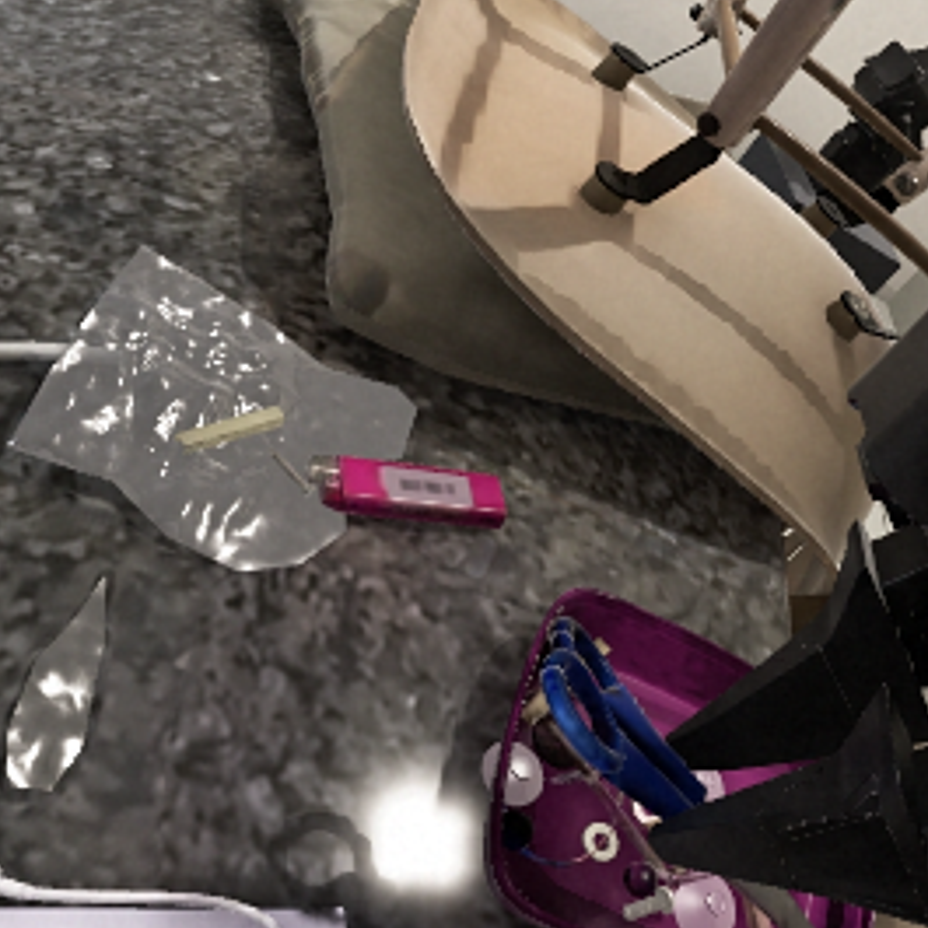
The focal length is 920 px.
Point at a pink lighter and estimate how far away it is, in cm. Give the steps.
Position in the image: (397, 488)
Edges: (308, 481), (503, 500)
Span in the image = √((503 − 308)² + (500 − 481)²) = 196 px
Real span ≈ 7.9 cm
Distance = focal length × real span / span in the image = 920 × 7.9 / 196 = 37.1 cm
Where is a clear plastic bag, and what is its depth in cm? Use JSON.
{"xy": [85, 407], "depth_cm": 30.6}
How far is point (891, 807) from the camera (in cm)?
14.4
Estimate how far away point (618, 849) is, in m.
0.315
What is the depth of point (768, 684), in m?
0.218
